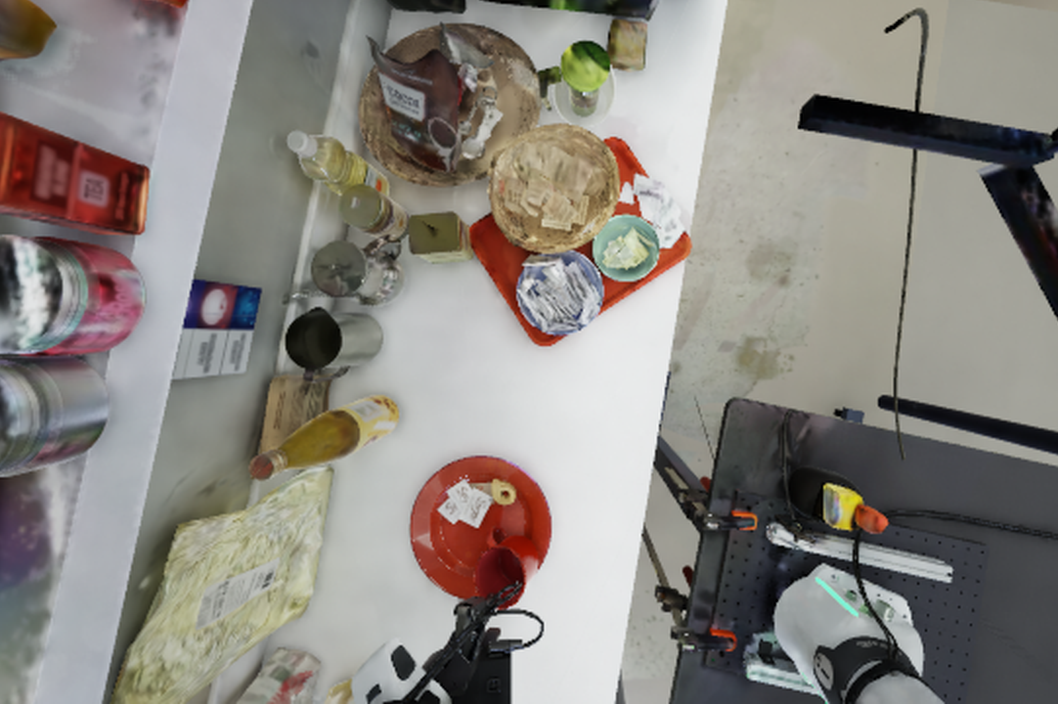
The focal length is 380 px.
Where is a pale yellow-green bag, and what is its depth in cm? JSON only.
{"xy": [216, 616], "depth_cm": 54.1}
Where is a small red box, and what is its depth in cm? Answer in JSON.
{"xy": [38, 157], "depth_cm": 18.8}
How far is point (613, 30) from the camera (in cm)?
70.5
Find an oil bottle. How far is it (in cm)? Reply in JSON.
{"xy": [319, 163], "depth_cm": 55.9}
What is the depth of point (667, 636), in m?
1.566
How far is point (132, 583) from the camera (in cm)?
45.9
